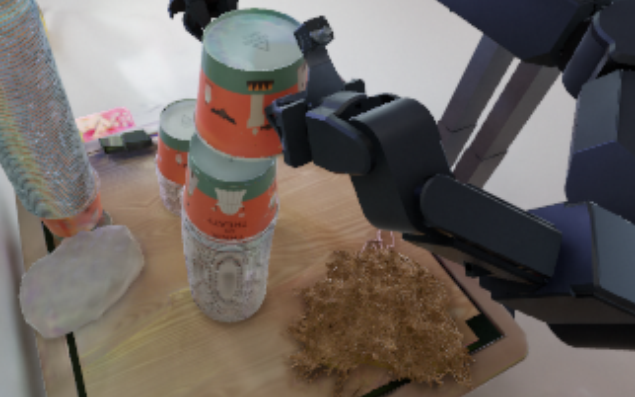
What distance is the orange paper cup at (233, 204) from the camera at?
about 65.5 centimeters

Work out how far pixel (466, 376) is from the orange paper cup at (233, 204).
about 60.4 centimeters

Check which of pixel (462, 131) and pixel (68, 285) is farther from the camera.
pixel (462, 131)

From where this photo was taken, how far away is the flat grey slab at (50, 297)?
about 85.3 centimeters

how much further back is pixel (466, 376) compared to pixel (590, 78)
about 27.1 centimeters

In this picture, how far from the camera is pixel (330, 277)?
about 106.7 centimeters

distance from camera to pixel (99, 243)?
about 93.4 centimeters

